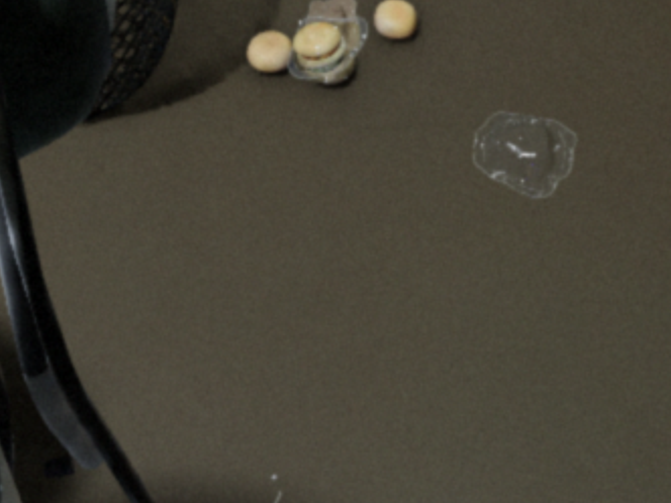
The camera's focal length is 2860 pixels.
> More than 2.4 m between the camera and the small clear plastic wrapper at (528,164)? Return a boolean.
false
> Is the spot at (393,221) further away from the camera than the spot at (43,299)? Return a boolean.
true
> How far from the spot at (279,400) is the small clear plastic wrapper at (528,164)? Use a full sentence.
The spot at (279,400) lies at a distance from the small clear plastic wrapper at (528,164) of about 0.17 m.
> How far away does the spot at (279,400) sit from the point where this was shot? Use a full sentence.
The picture puts the spot at (279,400) at a depth of 1.31 m.
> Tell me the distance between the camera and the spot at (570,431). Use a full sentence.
The camera sees the spot at (570,431) at a depth of 1.30 m.
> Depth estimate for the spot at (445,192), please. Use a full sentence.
The spot at (445,192) sits 1.38 m from the camera.
